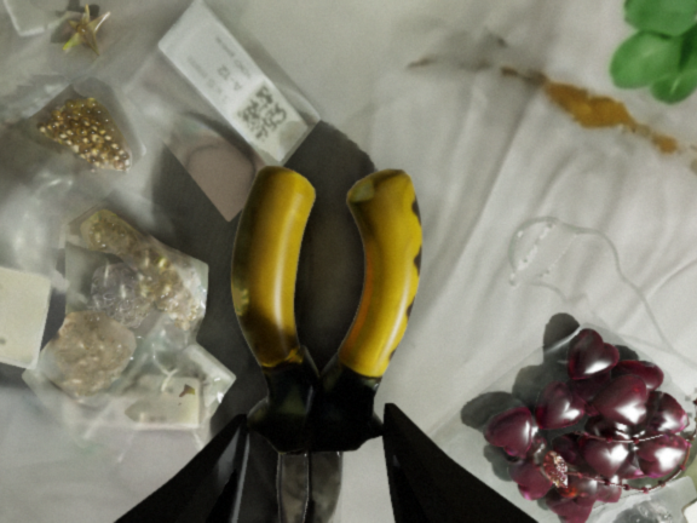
Q: Tell me whether the clear bag at (230, 87) is closer to the camera than the point at (436, 475).
A: nope
Q: Tell me whether the point at (222, 477) is closer to the camera than the point at (318, 444).
A: yep
Q: How long would a straight line from the point at (222, 477) to the clear bag at (230, 87) be, in centimeters?
A: 10.7 centimetres
Q: What's the 3D distance the point at (294, 219) to the point at (353, 402), in centimeters?
A: 5.9 centimetres
